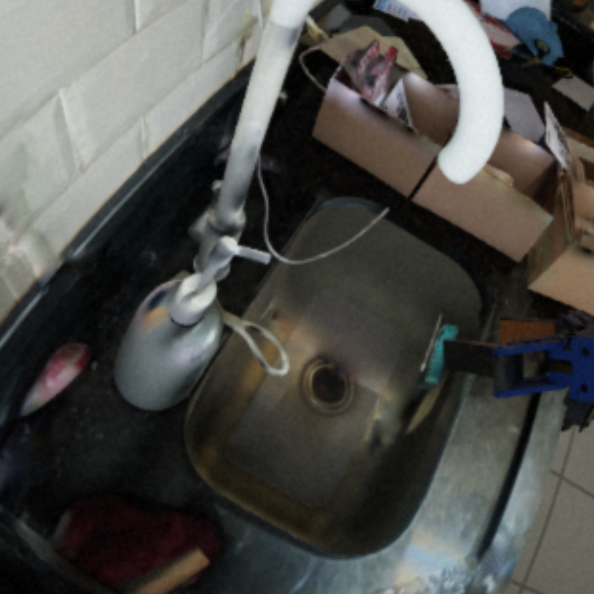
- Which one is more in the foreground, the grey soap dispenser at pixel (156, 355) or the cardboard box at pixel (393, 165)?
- The grey soap dispenser
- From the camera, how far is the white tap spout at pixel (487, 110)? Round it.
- About 24 cm
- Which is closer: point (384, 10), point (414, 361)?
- Point (414, 361)
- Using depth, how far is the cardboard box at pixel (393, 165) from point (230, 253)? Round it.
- About 39 cm
